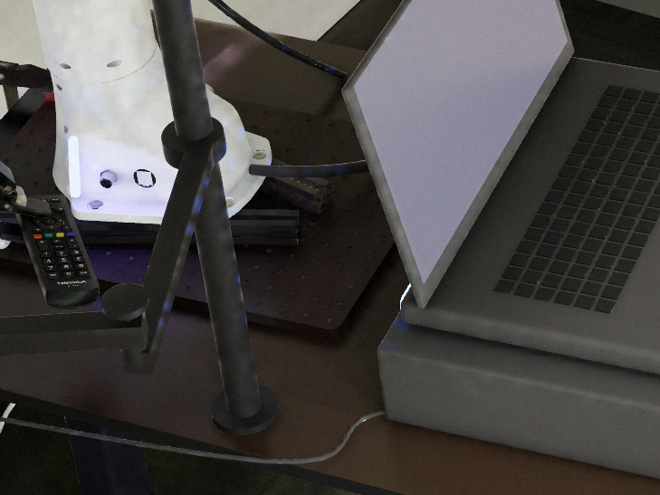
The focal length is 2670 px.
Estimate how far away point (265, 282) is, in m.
2.595
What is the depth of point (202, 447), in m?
2.444
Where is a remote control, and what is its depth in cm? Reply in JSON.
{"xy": [65, 288], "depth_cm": 240.8}
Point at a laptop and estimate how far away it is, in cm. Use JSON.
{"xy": [540, 252], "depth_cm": 243.6}
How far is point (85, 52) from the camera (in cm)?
257.8
